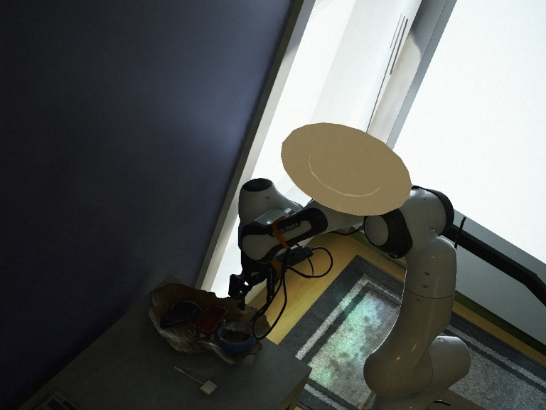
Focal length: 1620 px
Compute the depth of point (x=364, y=386) in camera coordinates. -> 16.7 ft
How far into the scene is the black curved eyewear at (x=193, y=307), counting from the camera? -> 13.2 ft
What is the depth value of the blue masking tape at (x=242, y=328)? -> 13.1 ft
